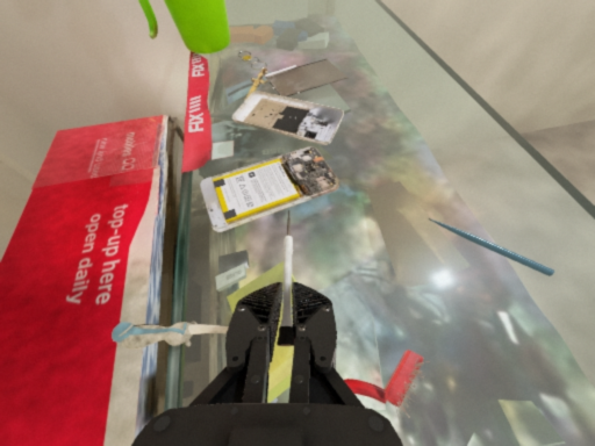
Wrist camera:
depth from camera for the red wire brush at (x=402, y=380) 17.2 centimeters.
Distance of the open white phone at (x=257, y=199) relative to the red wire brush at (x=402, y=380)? 21.1 centimeters.
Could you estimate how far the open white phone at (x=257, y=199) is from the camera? 26.7 centimeters.
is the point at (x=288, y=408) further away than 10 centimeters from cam Nope.
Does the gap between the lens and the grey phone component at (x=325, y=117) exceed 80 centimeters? Nope.
